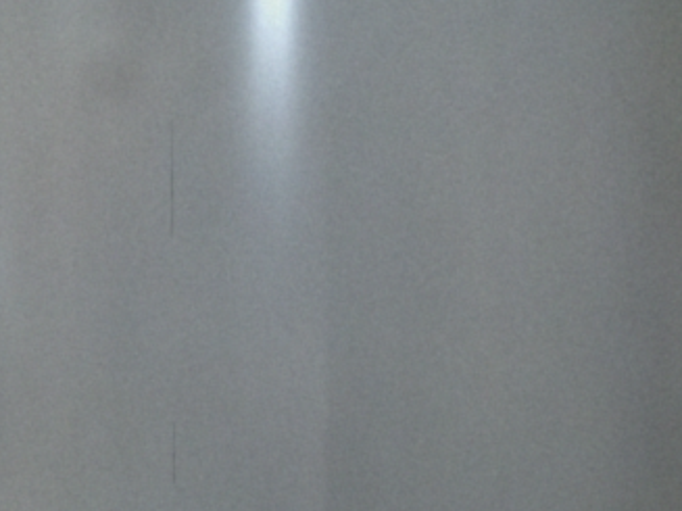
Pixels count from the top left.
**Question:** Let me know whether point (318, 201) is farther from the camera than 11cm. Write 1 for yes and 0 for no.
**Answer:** 0

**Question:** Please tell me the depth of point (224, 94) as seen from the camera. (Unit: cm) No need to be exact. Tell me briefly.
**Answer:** The depth of point (224, 94) is 7cm.

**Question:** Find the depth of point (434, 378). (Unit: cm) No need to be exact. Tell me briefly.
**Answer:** The depth at point (434, 378) is 7cm.

